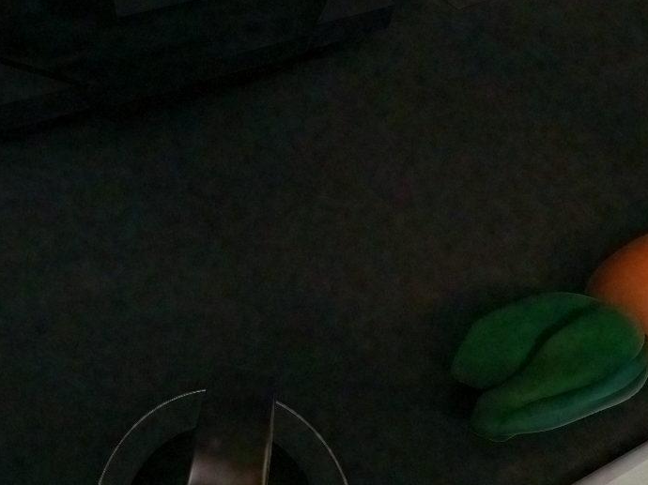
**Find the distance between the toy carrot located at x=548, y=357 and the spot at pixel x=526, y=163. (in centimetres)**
roughly 10.5 centimetres

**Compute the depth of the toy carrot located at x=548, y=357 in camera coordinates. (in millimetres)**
roughly 151 millimetres

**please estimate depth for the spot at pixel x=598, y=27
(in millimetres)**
roughly 299 millimetres

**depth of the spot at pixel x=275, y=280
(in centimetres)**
roughly 17.8 centimetres

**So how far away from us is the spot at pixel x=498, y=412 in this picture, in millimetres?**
roughly 147 millimetres

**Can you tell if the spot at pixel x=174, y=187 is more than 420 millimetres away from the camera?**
nope

